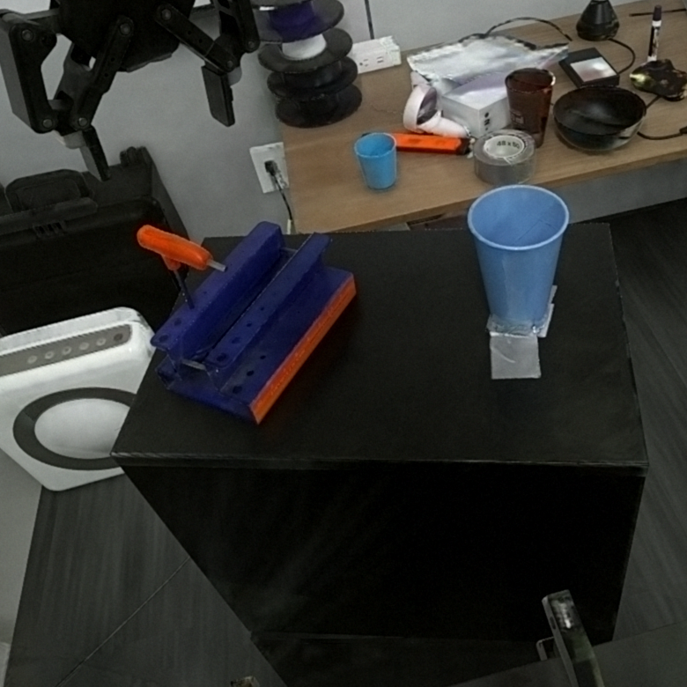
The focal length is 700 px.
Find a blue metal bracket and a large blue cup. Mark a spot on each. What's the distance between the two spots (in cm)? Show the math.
Blue metal bracket: pixel (243, 335), depth ≈ 65.2 cm
Large blue cup: pixel (520, 281), depth ≈ 64.6 cm
Gap across the image ≈ 26.0 cm
Depth gap = 65.2 - 64.6 = 0.6 cm
Total distance = √(gap across the image² + depth gap²) = √(26.0² + 0.6²) = 26.0 cm
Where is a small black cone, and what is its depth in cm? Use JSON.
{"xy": [600, 19], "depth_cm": 158.9}
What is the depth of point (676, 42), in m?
1.571
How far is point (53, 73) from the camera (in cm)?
162.0
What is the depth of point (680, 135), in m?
1.324
